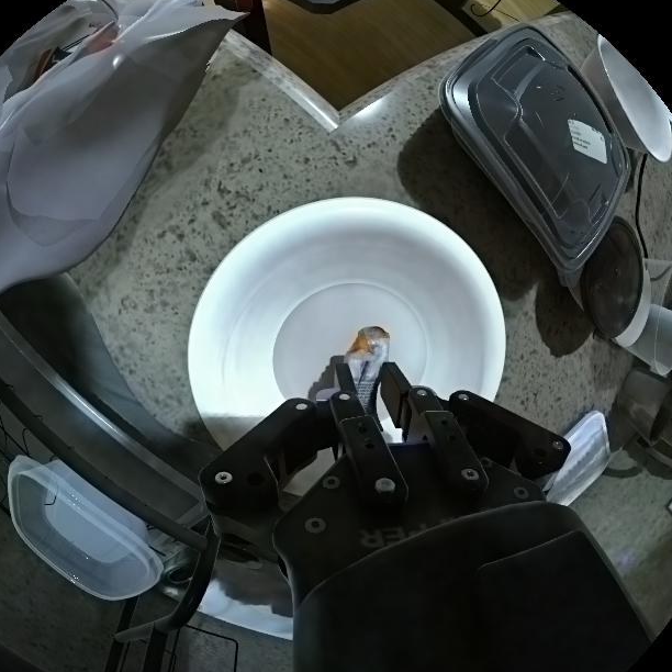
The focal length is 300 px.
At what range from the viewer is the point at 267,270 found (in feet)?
0.572

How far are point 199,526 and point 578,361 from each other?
1.542 ft

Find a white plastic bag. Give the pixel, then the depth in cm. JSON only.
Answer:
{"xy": [29, 194], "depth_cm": 10.2}

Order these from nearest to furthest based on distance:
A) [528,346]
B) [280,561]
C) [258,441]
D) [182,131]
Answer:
[280,561]
[258,441]
[182,131]
[528,346]

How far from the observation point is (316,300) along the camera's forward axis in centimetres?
20.9

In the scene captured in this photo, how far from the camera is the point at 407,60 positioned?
2.747 ft

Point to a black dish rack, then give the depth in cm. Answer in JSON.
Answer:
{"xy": [206, 555], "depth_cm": 17.2}

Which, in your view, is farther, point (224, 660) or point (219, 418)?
point (224, 660)

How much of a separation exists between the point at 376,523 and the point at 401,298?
0.170 metres

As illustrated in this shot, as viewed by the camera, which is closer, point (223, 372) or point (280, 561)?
point (280, 561)

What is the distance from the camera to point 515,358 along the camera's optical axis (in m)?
0.253

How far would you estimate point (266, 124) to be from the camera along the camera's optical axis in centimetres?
17.8

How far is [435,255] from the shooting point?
17.9 centimetres

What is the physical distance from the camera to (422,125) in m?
0.188

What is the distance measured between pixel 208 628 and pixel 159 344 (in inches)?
19.82

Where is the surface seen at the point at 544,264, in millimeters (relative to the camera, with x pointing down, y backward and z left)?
(-70, -230, -191)

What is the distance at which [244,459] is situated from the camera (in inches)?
3.35

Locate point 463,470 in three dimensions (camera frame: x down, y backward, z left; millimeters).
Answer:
(37, -75, -37)

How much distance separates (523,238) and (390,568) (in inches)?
10.62
